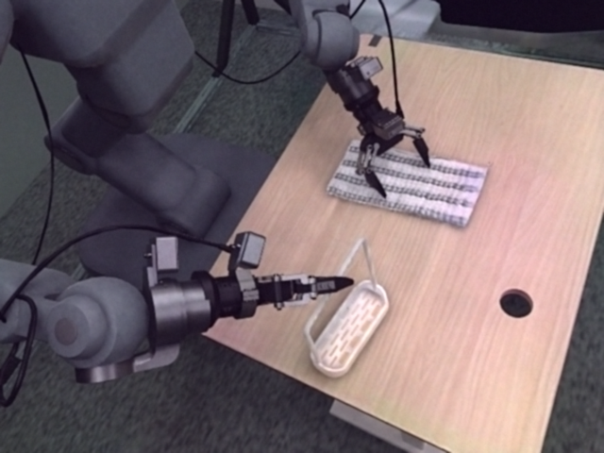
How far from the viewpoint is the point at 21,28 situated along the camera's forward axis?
0.743 meters

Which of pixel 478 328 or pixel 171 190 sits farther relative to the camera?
pixel 171 190

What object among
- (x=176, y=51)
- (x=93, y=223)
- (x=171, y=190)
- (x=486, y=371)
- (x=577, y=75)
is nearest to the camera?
(x=486, y=371)

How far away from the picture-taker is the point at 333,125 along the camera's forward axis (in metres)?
1.063

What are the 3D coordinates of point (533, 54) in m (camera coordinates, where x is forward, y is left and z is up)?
(1.842, -0.857, 0.637)

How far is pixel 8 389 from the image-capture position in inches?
62.18

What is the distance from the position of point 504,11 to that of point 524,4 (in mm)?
74

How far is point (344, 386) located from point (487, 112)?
0.609 m

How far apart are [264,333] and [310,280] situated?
0.285m

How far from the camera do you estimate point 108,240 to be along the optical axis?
1.500 meters

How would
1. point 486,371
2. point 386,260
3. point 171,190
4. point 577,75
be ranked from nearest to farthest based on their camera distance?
point 486,371 < point 386,260 < point 577,75 < point 171,190

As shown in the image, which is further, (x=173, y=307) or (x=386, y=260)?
(x=386, y=260)

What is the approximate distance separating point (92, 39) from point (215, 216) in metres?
0.741

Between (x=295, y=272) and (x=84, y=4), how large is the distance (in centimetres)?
53.4

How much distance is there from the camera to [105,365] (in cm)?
49.9

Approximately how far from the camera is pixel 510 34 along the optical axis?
1979 mm

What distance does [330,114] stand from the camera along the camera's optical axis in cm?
108.1

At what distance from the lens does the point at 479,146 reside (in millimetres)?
959

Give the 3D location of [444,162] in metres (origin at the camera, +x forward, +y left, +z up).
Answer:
(0.946, -0.270, 0.121)

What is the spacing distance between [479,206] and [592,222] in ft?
0.588

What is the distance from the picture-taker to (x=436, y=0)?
2.044 metres

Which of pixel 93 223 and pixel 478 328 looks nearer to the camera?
pixel 478 328

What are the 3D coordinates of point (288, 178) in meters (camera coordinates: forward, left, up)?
(1.012, 0.028, 0.097)
